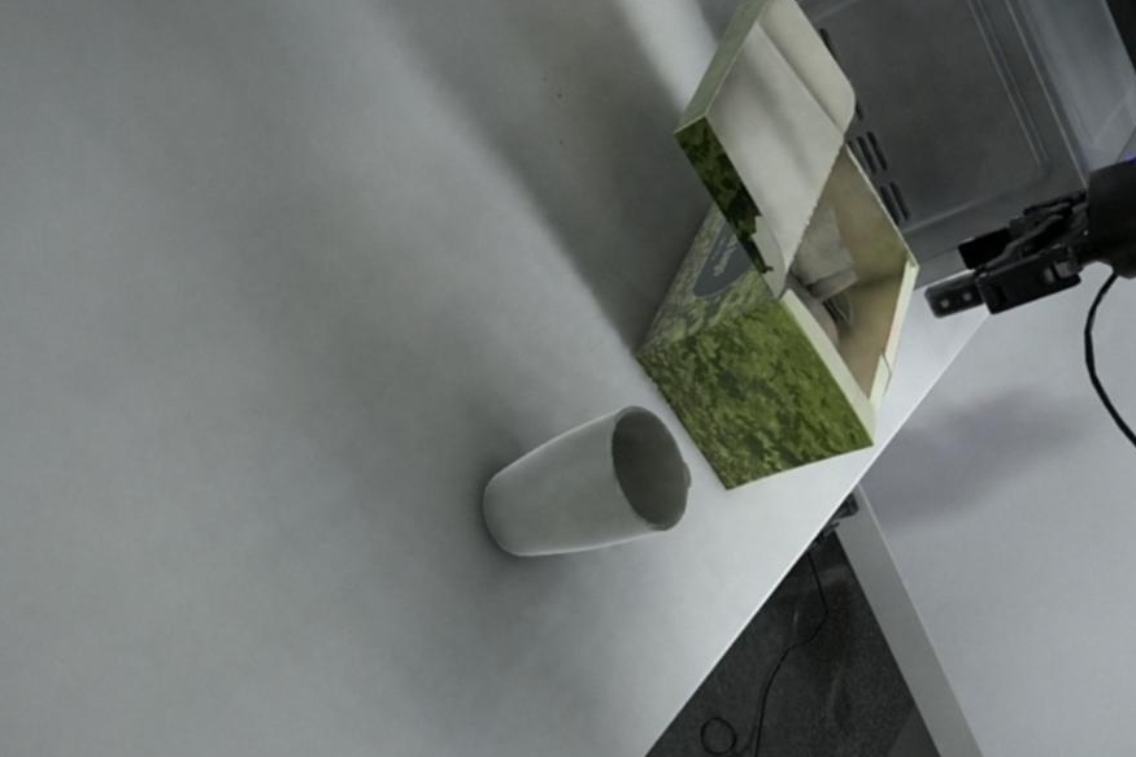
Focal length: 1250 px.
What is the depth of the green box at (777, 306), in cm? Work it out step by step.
Actual size ≈ 35.2 cm
Endpoints: (748, 482), (822, 41)
Size in pixels = √((822 − 748)² + (482 − 41)²) = 447 px
Depth = focal length × actual size ÷ size in pixels = 1250 × 35.2 ÷ 447 = 98.4 cm
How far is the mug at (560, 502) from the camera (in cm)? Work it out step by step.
Actual size ≈ 11.6 cm
Endpoints: (490, 531), (681, 454)
Size in pixels = √((681 − 490)² + (531 − 454)²) = 206 px
Depth = focal length × actual size ÷ size in pixels = 1250 × 11.6 ÷ 206 = 70.4 cm
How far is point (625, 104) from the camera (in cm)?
98.9
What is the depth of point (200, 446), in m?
0.578
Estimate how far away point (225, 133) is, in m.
0.647
